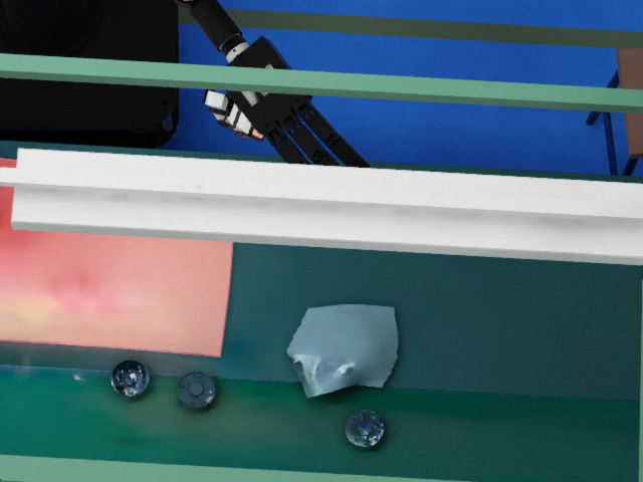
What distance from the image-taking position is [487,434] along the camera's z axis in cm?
479.0

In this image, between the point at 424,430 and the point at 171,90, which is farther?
the point at 171,90

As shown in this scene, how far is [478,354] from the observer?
190.34 inches

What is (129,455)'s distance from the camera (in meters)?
4.768

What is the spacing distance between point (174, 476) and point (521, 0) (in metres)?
2.475

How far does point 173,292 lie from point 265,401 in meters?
0.269

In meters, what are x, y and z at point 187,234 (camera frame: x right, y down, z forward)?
(-0.199, -0.010, 3.864)

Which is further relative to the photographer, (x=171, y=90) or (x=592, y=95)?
(x=171, y=90)

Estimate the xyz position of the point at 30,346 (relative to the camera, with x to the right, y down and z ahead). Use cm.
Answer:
(-53.8, 19.6, 482.7)

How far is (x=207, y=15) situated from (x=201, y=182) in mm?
650

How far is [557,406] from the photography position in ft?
15.772

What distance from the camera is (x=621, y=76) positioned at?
5371 millimetres

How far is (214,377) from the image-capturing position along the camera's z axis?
189.57 inches

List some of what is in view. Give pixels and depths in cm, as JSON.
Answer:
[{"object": "pale irregular sheet", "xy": [322, 337], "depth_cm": 481.7}]

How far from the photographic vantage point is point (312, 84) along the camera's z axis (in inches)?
153.15

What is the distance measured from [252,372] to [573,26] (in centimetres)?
147.5

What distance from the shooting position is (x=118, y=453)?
4.769 metres

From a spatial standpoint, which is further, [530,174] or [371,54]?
[371,54]
